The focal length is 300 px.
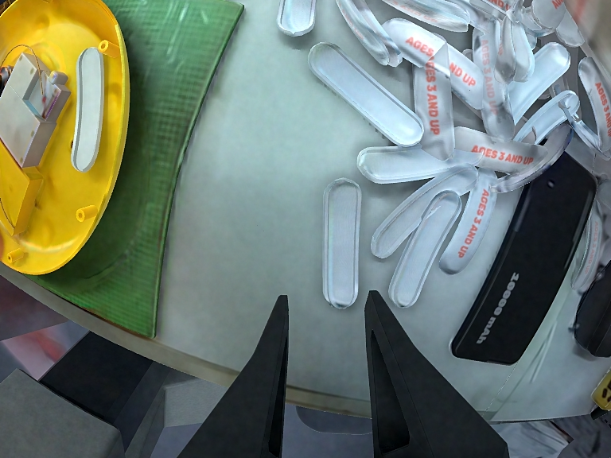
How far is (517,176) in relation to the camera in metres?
0.15

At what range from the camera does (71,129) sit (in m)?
0.14

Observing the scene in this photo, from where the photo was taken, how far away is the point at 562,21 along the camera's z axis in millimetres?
97

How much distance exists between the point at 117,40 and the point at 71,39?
0.157 ft

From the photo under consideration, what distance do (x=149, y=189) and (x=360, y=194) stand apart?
11.8 cm

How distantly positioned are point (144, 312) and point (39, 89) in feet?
0.54

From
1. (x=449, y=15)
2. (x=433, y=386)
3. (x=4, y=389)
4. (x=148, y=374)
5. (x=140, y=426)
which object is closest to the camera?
(x=433, y=386)

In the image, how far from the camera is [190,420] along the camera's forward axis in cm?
61.5

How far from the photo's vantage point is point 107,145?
0.14 m

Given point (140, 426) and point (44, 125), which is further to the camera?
point (140, 426)

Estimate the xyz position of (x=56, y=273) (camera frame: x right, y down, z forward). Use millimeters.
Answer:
(-186, 33, 171)

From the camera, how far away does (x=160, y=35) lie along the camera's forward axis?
135 millimetres

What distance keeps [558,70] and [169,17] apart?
0.23 meters

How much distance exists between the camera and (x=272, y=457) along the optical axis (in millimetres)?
70

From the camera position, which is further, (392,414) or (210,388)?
(210,388)

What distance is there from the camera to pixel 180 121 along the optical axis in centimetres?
14.8

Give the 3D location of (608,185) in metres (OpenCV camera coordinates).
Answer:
(0.237, -0.034, 0.150)
